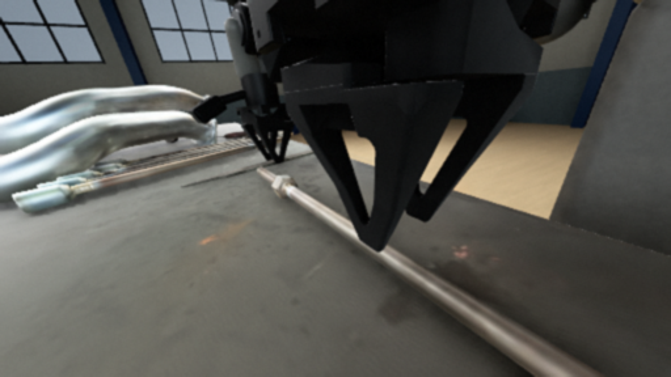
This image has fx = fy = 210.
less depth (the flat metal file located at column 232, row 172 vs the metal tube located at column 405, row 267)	the metal tube
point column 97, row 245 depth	190 millimetres
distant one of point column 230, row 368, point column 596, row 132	point column 596, row 132
